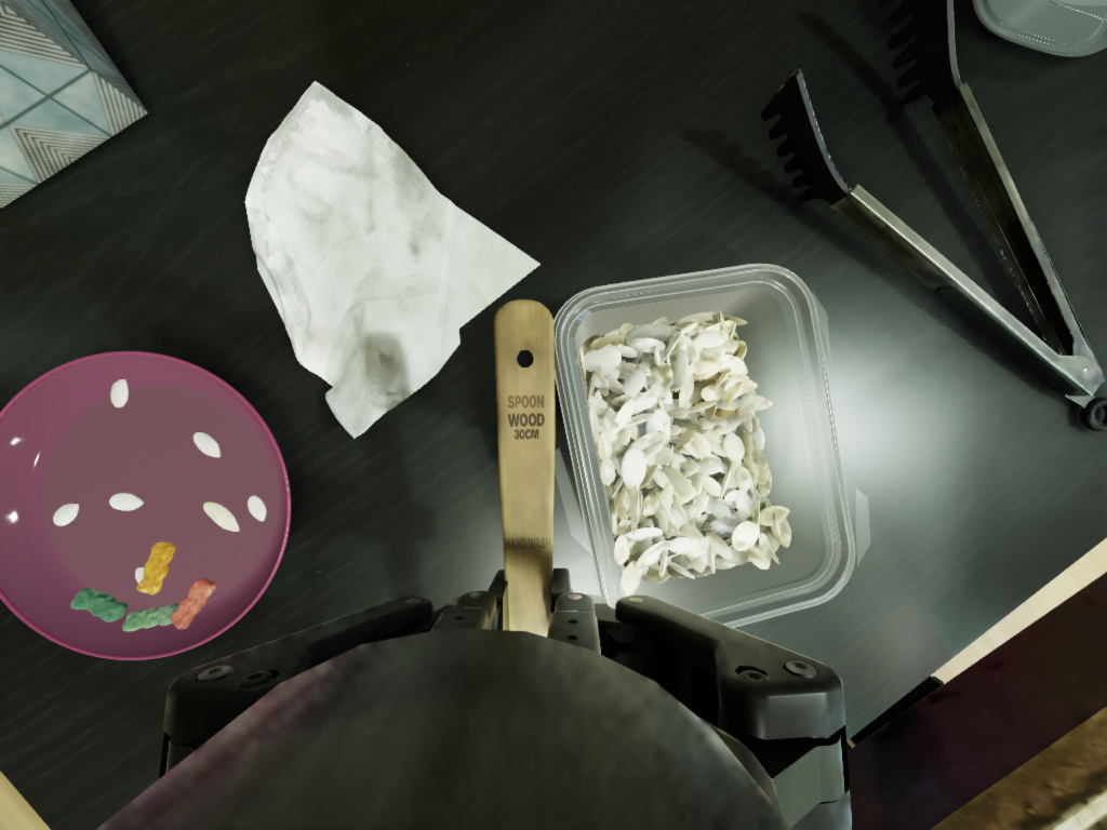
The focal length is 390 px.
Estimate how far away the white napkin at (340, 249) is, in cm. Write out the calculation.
Physical span ≈ 16.1 cm
Edge pixels: (255, 169), (450, 354)
Apparent span = √((450 - 255)² + (354 - 169)²) = 269 px
Depth = focal length × physical span / apparent span = 390 × 16.1 / 269 = 23.3 cm
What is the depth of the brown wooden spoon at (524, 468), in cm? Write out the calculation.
Physical span ≈ 2.0 cm
Edge pixels: (499, 468), (554, 468)
Apparent span = 554 - 499 = 55 px
Depth = focal length × physical span / apparent span = 390 × 2.0 / 55 = 14.2 cm
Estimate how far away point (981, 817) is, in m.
0.24
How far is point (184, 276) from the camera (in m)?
0.25
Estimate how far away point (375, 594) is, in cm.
26.0
